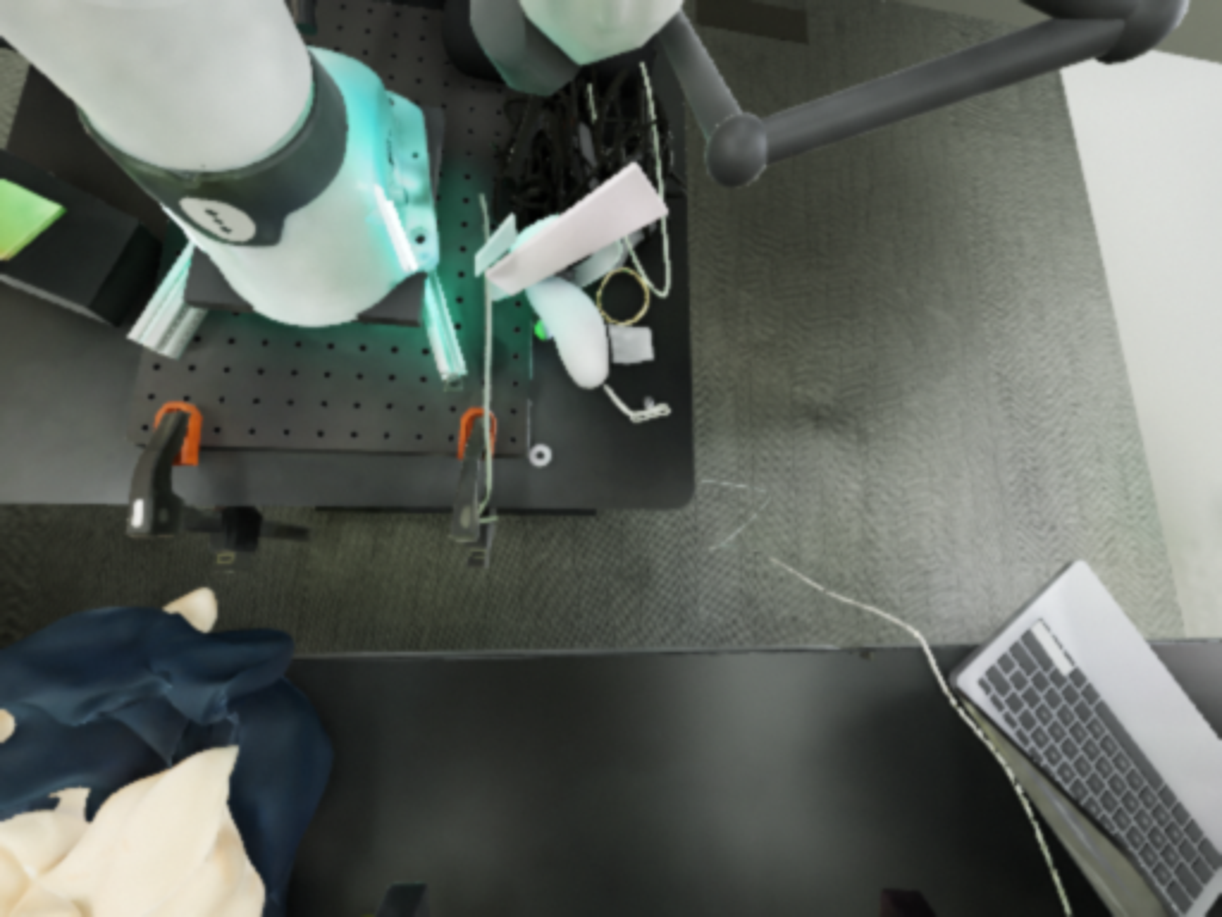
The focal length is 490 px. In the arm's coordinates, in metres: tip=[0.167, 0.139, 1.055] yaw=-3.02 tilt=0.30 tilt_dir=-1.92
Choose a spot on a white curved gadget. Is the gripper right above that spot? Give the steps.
White curved gadget: at (576, 316)
Spot straight below the gripper: (550, 587)
Error right in the image ≈ -0.002 m
Error up in the image ≈ 0.258 m
Image right, in the arm's axes = (cos(yaw), sin(yaw)) = (cos(-3.02), sin(-3.02)) = (-0.993, -0.121)
Image up, in the arm's axes = (-sin(yaw), cos(yaw)) = (0.121, -0.993)
Move = error right × image right + error up × image up = -0.002 × (-0.993, -0.121) + 0.258 × (0.121, -0.993) = (0.033, -0.256) m
Goal = tip + move = (0.167, 0.139) + (0.033, -0.256) = (0.200, -0.117) m
Length of the move = √(0.033² + (-0.256)²) = 0.258 m
Lined up (within 0.02 m)? 0.258 ≥ 0.02, so no
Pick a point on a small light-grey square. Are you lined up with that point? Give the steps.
Small light-grey square: at (633, 349)
Spot straight below the gripper: (550, 587)
Error right in the image ≈ 0.055 m
Error up in the image ≈ 0.255 m
Image right, in the arm's axes = (cos(yaw), sin(yaw)) = (cos(-3.02), sin(-3.02)) = (-0.993, -0.121)
Image up, in the arm's axes = (-sin(yaw), cos(yaw)) = (0.121, -0.993)
Move = error right × image right + error up × image up = 0.055 × (-0.993, -0.121) + 0.255 × (0.121, -0.993) = (-0.024, -0.260) m
Goal = tip + move = (0.167, 0.139) + (-0.024, -0.260) = (0.143, -0.121) m
Length of the move = √((-0.024)² + (-0.260)²) = 0.261 m
Lined up (within 0.02 m)? 0.261 ≥ 0.02, so no
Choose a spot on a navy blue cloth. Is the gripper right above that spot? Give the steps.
Navy blue cloth: at (58, 684)
Spot straight below the gripper: (550, 587)
Error right in the image ≈ -0.329 m
Error up in the image ≈ -0.013 m
Image right, in the arm's axes = (cos(yaw), sin(yaw)) = (cos(-3.02), sin(-3.02)) = (-0.993, -0.121)
Image up, in the arm's axes = (-sin(yaw), cos(yaw)) = (0.121, -0.993)
Move = error right × image right + error up × image up = -0.329 × (-0.993, -0.121) + (-0.013) × (0.121, -0.993) = (0.325, 0.053) m
Goal = tip + move = (0.167, 0.139) + (0.325, 0.053) = (0.492, 0.192) m
Length of the move = √(0.325² + 0.053²) = 0.329 m
Lined up (within 0.02 m)? 0.329 ≥ 0.02, so no
